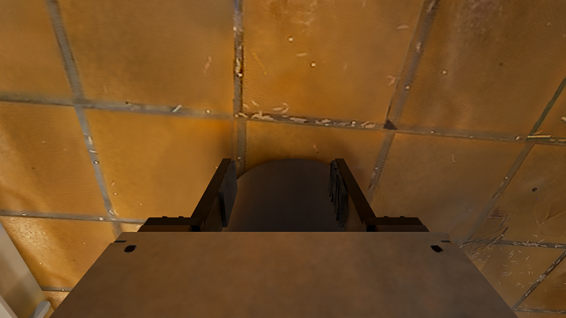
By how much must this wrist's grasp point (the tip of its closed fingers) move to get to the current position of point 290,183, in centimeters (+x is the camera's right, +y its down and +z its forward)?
(1.4, 3.2, 30.4)

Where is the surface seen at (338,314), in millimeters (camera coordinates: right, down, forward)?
(17, 47, 84)

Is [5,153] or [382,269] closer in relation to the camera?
[382,269]

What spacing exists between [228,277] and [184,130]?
53.5 centimetres

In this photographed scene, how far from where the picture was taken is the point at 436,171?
0.647m

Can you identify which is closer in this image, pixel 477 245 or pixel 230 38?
pixel 230 38

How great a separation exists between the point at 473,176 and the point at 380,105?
1.028ft

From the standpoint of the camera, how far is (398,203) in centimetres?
69.8

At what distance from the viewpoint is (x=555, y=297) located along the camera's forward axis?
3.012 ft

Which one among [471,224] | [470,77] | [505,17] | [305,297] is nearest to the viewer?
[305,297]

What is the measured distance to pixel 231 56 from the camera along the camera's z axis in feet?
1.664

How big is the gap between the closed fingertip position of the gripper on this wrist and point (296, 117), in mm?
376

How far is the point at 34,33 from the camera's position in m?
0.485

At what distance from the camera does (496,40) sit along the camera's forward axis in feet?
1.630

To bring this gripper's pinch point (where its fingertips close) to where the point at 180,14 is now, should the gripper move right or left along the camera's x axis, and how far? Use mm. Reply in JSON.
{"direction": "left", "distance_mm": 176}

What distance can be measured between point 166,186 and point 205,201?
0.564 m

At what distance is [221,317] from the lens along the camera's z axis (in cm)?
8.3

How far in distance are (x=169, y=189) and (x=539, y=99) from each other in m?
0.825

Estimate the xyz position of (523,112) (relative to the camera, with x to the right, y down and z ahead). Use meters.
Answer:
(0.501, -0.097, 0.571)

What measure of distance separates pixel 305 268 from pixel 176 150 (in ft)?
1.868

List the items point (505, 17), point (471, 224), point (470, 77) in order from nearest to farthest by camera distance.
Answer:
point (505, 17)
point (470, 77)
point (471, 224)

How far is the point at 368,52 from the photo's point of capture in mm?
506

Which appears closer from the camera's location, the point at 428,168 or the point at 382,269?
the point at 382,269

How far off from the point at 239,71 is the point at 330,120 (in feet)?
0.687

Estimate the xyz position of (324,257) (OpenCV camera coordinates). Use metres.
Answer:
(0.016, 0.038, 0.105)

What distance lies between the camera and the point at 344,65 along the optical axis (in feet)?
1.699

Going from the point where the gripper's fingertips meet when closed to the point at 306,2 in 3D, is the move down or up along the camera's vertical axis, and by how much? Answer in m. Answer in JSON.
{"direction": "up", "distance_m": 0.278}
